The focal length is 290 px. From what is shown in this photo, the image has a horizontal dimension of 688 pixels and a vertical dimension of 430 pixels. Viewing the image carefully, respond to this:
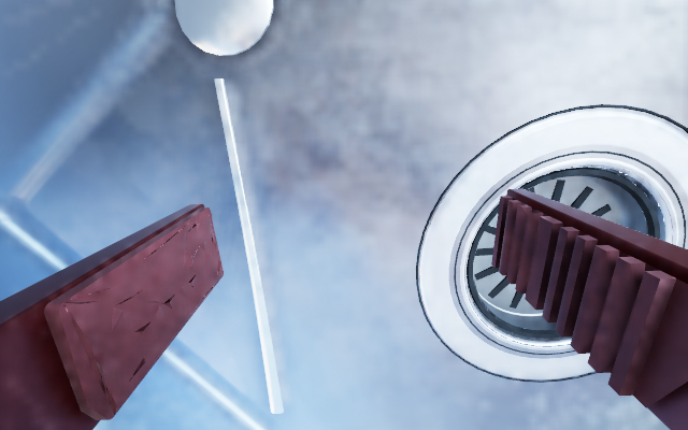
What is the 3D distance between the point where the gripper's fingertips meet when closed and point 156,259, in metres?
0.046

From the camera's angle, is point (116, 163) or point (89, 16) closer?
point (89, 16)

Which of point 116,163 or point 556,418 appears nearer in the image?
point 116,163

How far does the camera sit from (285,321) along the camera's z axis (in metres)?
0.118

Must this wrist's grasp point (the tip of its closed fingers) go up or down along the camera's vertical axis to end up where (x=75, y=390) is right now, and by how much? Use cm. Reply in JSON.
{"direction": "down", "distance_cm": 1.9}

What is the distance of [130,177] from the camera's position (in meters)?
0.101

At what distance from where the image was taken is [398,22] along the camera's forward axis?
0.086 meters

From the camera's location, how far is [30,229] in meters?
0.107

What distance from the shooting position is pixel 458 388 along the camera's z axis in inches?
5.01

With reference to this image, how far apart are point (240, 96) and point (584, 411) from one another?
0.641 feet

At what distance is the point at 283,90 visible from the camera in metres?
0.092

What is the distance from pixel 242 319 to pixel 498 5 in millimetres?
141

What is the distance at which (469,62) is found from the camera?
89 mm

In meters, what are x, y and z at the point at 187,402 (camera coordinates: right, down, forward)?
(-0.064, 0.076, 0.116)

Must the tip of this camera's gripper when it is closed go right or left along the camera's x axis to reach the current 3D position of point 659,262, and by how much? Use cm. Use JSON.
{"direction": "right", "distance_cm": 4.0}

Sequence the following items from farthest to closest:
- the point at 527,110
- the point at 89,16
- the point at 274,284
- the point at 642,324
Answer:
1. the point at 274,284
2. the point at 527,110
3. the point at 89,16
4. the point at 642,324

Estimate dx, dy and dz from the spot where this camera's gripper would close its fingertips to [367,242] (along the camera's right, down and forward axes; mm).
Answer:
(6, 4, 28)

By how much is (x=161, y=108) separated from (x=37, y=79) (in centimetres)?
2.8

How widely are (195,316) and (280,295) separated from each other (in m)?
0.037

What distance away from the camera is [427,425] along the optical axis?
0.440ft

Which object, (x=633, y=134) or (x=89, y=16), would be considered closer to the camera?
(x=89, y=16)

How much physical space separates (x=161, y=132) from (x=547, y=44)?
0.126 m

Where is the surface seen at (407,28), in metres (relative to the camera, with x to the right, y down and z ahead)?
(0.019, -0.056, 0.087)

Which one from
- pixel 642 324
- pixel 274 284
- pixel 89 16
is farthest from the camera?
pixel 274 284

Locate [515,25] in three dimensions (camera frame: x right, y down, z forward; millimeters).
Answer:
(52, -57, 86)

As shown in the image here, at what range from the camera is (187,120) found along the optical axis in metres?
0.095

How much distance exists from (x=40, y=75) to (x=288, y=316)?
4.18 inches
